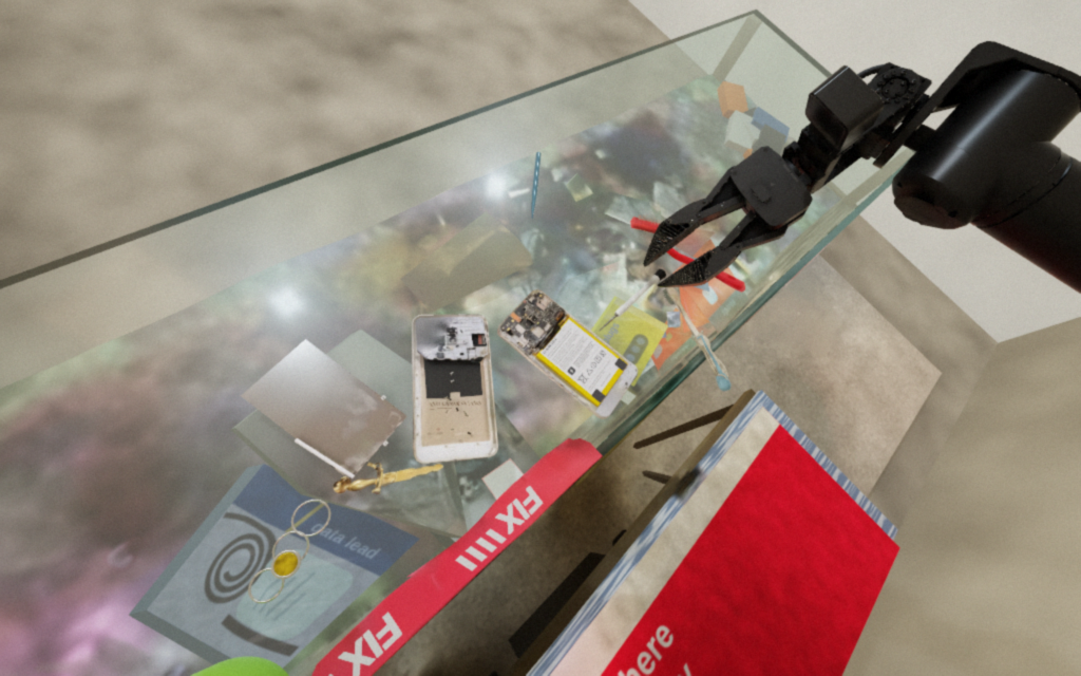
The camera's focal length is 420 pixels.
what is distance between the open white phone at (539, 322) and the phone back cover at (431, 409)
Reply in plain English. The distance of the open white phone at (539, 322) from the phone back cover at (431, 409) is about 15 cm.
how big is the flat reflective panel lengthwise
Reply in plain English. The actual length of the flat reflective panel is close to 13 cm.
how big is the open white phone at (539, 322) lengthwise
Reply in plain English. Based on the photo, the length of the open white phone at (539, 322) is estimated at 14 cm.
